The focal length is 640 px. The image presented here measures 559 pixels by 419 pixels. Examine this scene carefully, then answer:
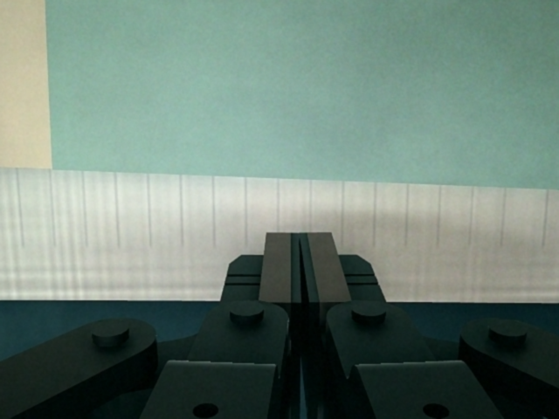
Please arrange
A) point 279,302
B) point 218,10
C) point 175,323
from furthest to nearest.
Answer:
point 175,323, point 218,10, point 279,302

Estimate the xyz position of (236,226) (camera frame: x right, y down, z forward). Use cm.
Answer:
(-1.1, 0.4, 16.0)

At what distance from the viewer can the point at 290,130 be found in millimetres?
153

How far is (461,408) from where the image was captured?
6.2 cm

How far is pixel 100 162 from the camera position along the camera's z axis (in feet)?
0.504

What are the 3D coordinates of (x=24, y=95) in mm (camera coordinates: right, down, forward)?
(-59, -27, 149)

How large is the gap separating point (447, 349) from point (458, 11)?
0.087 meters

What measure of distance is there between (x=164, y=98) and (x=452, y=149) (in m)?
0.070

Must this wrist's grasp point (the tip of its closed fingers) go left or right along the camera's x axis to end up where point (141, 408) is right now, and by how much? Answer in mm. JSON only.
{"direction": "left", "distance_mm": 22}

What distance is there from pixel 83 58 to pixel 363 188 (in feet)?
0.240

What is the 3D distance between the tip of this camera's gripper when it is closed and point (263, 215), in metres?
0.033

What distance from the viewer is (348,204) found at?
15.9 cm

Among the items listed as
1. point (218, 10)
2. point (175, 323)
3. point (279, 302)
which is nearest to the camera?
point (279, 302)

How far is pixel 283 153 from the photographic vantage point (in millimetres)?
154

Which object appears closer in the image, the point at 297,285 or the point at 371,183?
the point at 297,285

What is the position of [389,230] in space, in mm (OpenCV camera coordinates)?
(28, 5, 160)

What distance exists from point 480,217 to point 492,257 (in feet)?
0.036

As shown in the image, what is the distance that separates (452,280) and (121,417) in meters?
0.103

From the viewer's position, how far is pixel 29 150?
153 millimetres

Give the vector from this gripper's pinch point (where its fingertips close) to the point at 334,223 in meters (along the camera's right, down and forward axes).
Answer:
(0.010, -0.013, 0.029)

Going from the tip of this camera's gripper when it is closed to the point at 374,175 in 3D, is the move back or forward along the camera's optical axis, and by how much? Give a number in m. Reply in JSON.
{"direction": "forward", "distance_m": 0.025}

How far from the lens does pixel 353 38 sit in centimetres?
14.8

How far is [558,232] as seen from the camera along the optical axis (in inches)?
6.30

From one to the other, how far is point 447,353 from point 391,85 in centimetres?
7.7

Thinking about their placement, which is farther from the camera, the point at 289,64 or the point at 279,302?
the point at 289,64

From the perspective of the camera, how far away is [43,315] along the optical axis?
0.550ft
